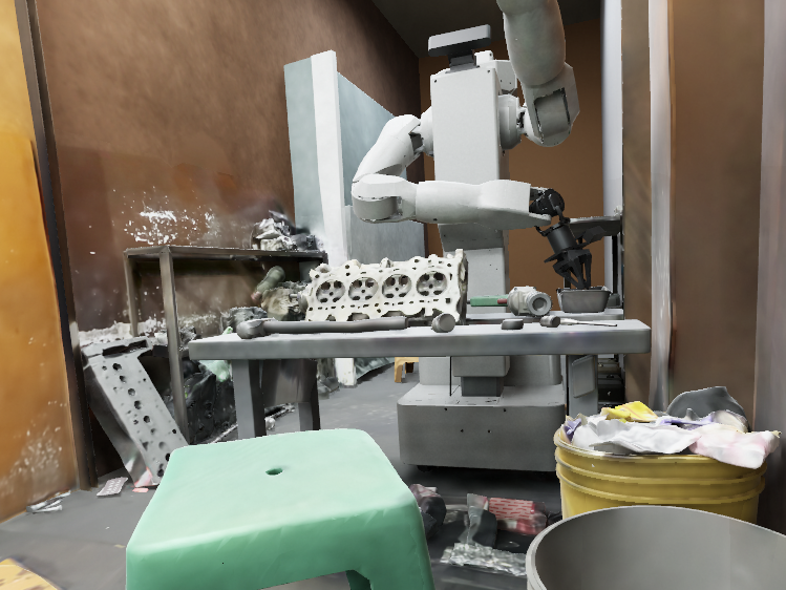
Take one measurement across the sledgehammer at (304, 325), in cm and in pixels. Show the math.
Physical size ≈ 35.4 cm
Opposite edges: (237, 329), (408, 321)
Apparent size = √((408 − 237)² + (329 − 321)²) = 171 px
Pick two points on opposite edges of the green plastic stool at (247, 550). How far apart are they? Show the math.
Physical size ≈ 28.4 cm
Opposite edges: (126, 550), (428, 550)
Apparent size = 428 − 126 = 302 px
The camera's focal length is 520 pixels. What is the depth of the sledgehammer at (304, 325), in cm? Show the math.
Depth = focal length × physical size / apparent size = 520 × 35.4 / 171 = 107.6 cm
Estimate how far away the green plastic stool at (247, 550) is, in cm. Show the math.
Depth = focal length × physical size / apparent size = 520 × 28.4 / 302 = 48.9 cm
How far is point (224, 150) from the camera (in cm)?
243.4
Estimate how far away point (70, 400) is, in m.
1.638
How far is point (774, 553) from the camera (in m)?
0.541
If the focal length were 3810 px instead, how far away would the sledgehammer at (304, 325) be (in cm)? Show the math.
Depth = focal length × physical size / apparent size = 3810 × 35.4 / 171 = 788.7 cm
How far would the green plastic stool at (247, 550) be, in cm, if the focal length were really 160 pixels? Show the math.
Depth = focal length × physical size / apparent size = 160 × 28.4 / 302 = 15.0 cm
